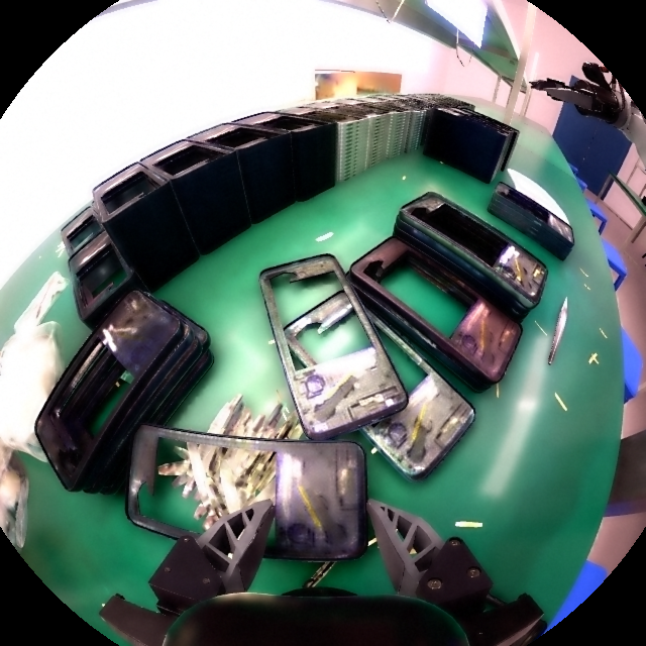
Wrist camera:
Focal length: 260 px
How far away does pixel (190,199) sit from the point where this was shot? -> Looking through the camera, pixel (190,199) is about 22.5 cm away.
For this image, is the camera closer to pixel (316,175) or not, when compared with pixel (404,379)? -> Nope
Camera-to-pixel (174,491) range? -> The camera sees pixel (174,491) at a depth of 15.3 cm.
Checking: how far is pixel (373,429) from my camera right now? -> Seen from the camera, pixel (373,429) lies at a depth of 17.8 cm.
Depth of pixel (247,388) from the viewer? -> In this image, the depth of pixel (247,388) is roughly 20.3 cm.
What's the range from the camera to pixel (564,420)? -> The distance from the camera to pixel (564,420) comes out to 17.3 cm.
